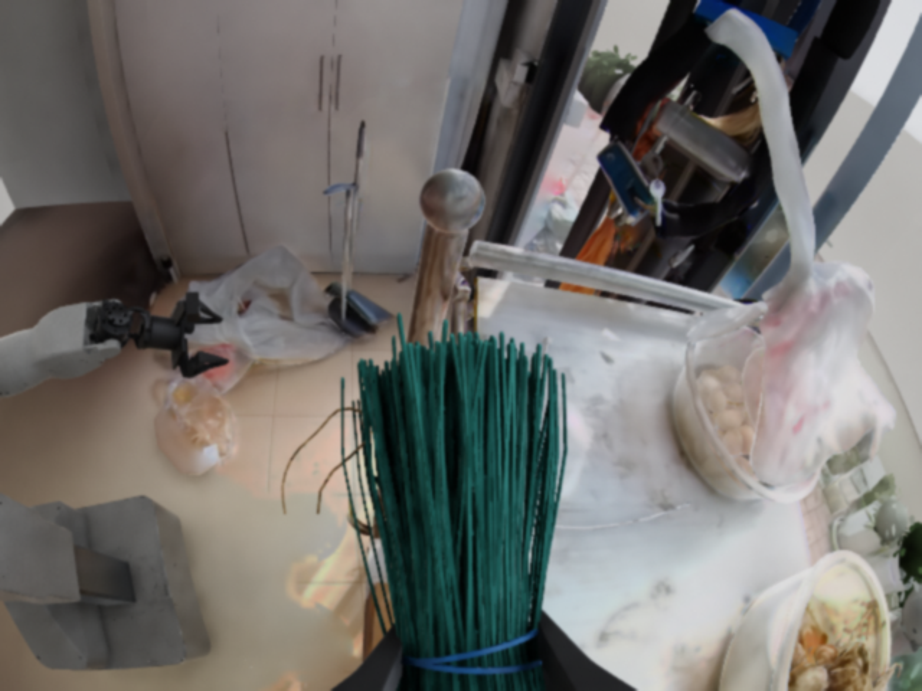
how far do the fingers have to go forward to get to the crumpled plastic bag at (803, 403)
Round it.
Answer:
7 cm
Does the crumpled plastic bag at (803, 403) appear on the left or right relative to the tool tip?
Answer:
Right
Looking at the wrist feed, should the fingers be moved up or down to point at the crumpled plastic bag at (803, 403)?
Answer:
Up
